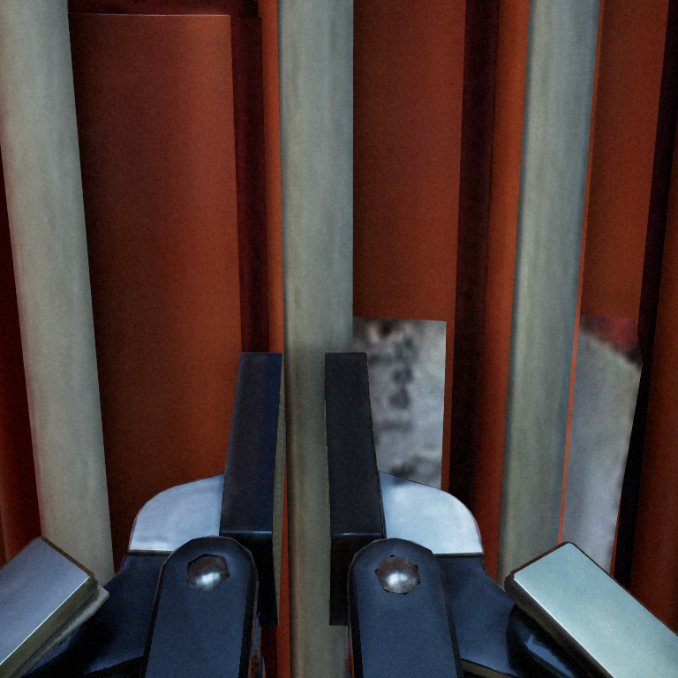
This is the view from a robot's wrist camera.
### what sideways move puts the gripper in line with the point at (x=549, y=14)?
Roughly 42 millimeters to the right.

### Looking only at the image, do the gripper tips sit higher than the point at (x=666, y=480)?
Yes.

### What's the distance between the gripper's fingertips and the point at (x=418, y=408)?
Estimated at 39 millimeters.

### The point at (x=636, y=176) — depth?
167 millimeters or so.

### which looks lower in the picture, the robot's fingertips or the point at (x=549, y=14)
In the picture, the robot's fingertips appear lower than the point at (x=549, y=14).

